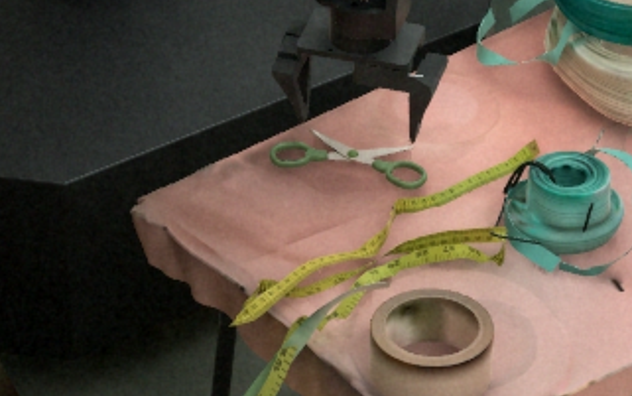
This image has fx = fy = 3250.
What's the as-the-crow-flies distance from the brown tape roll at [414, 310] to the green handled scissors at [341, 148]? 0.3m
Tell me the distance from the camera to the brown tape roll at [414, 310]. 2.7m
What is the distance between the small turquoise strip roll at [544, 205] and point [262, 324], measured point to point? 0.3m
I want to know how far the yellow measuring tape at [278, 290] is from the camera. 2.7m
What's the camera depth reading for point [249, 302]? 2.8m
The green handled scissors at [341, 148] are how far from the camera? 2.9m
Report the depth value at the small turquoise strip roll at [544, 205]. 2.8m
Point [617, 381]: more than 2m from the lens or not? yes
